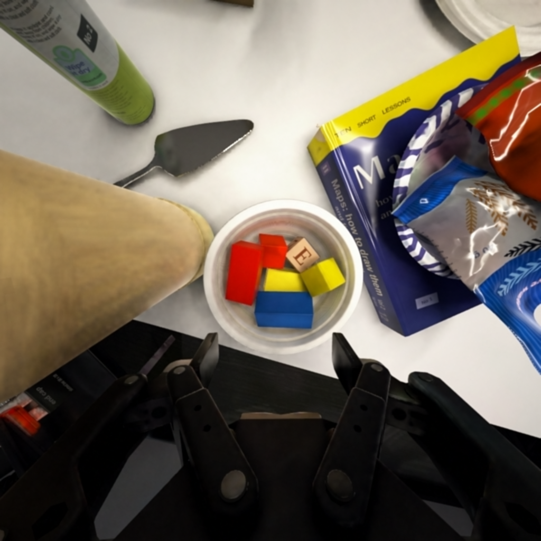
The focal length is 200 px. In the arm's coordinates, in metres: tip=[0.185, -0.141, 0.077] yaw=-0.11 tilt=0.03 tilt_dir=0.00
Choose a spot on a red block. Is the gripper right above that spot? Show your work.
Red block: at (242, 262)
Going straight down, the gripper lands at: (272, 310)
Error right in the picture ≈ -0.029 m
Error up in the picture ≈ 0.049 m
Picture right, in the arm's axes = (cos(yaw), sin(yaw)) = (cos(-0.11), sin(-0.11)) = (0.994, -0.110)
Picture up, in the arm's axes = (-sin(yaw), cos(yaw)) = (0.110, 0.994)
Move = error right × picture right + error up × picture up = -0.029 × (0.994, -0.110) + 0.049 × (0.110, 0.994) = (-0.023, 0.052) m
Target = tip + move = (0.185, -0.141) + (-0.023, 0.052) = (0.162, -0.089) m
Length of the move = √((-0.023)² + 0.052²) = 0.057 m
Lined up (within 0.02 m)? 0.057 ≥ 0.02, so no
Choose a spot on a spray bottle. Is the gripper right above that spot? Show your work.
Spray bottle: at (119, 84)
Going straight down, the gripper lands at: (272, 310)
Error right in the picture ≈ -0.130 m
Error up in the picture ≈ 0.201 m
Picture right, in the arm's axes = (cos(yaw), sin(yaw)) = (cos(-0.11), sin(-0.11)) = (0.994, -0.110)
Picture up, in the arm's axes = (-sin(yaw), cos(yaw)) = (0.110, 0.994)
Move = error right × picture right + error up × picture up = -0.130 × (0.994, -0.110) + 0.201 × (0.110, 0.994) = (-0.107, 0.214) m
Target = tip + move = (0.185, -0.141) + (-0.107, 0.214) = (0.078, 0.073) m
Length of the move = √((-0.107)² + 0.214²) = 0.239 m
Lined up (within 0.02 m)? 0.239 ≥ 0.02, so no
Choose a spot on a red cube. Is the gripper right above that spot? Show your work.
Red cube: at (272, 249)
Going straight down, the gripper lands at: (272, 310)
Error right in the picture ≈ 0.000 m
Error up in the picture ≈ 0.060 m
Picture right, in the arm's axes = (cos(yaw), sin(yaw)) = (cos(-0.11), sin(-0.11)) = (0.994, -0.110)
Picture up, in the arm's axes = (-sin(yaw), cos(yaw)) = (0.110, 0.994)
Move = error right × picture right + error up × picture up = 0.000 × (0.994, -0.110) + 0.060 × (0.110, 0.994) = (0.007, 0.060) m
Target = tip + move = (0.185, -0.141) + (0.007, 0.060) = (0.192, -0.081) m
Length of the move = √(0.007² + 0.060²) = 0.060 m
Lined up (within 0.02 m)? 0.060 ≥ 0.02, so no
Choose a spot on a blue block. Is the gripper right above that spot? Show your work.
Blue block: at (268, 311)
Going straight down, the gripper lands at: (272, 310)
Error right in the picture ≈ -0.005 m
Error up in the picture ≈ -0.002 m
Picture right, in the arm's axes = (cos(yaw), sin(yaw)) = (cos(-0.11), sin(-0.11)) = (0.994, -0.110)
Picture up, in the arm's axes = (-sin(yaw), cos(yaw)) = (0.110, 0.994)
Move = error right × picture right + error up × picture up = -0.005 × (0.994, -0.110) + (-0.002) × (0.110, 0.994) = (-0.005, -0.001) m
Target = tip + move = (0.185, -0.141) + (-0.005, -0.001) = (0.180, -0.142) m
Length of the move = √((-0.005)² + (-0.001)²) = 0.005 m
Lined up (within 0.02 m)? 0.005 < 0.02, so yes
